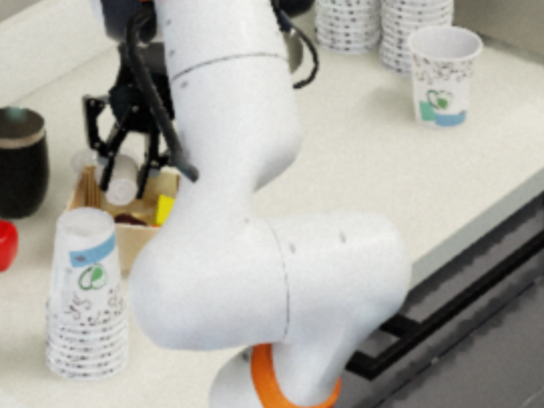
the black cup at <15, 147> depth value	3.2 m
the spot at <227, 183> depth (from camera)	2.5 m
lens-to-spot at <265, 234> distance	2.5 m
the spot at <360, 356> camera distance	3.2 m
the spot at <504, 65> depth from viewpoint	3.6 m
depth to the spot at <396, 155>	3.4 m
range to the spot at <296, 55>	2.7 m
